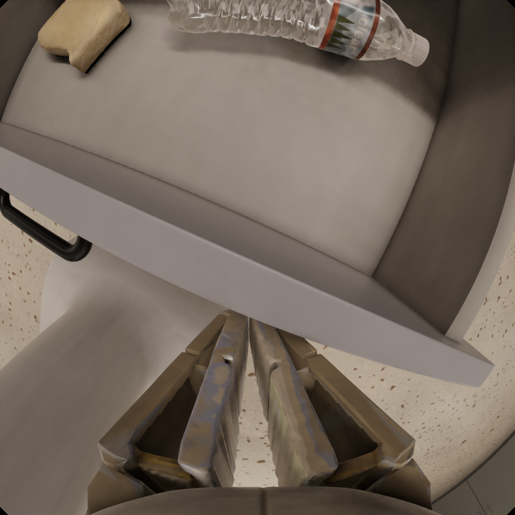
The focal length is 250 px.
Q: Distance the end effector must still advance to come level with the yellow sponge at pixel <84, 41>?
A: 3.1 inches
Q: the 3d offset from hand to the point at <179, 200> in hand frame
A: left by 1.5 inches, up by 2.2 inches and forward by 0.9 inches
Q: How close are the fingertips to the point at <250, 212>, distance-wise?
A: 3.7 inches
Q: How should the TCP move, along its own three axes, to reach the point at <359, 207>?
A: right by 3.5 inches, up by 1.7 inches and forward by 3.4 inches
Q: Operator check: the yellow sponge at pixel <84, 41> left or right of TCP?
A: left
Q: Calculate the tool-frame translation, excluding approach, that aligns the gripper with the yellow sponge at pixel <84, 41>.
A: left by 5.9 inches and up by 8.2 inches
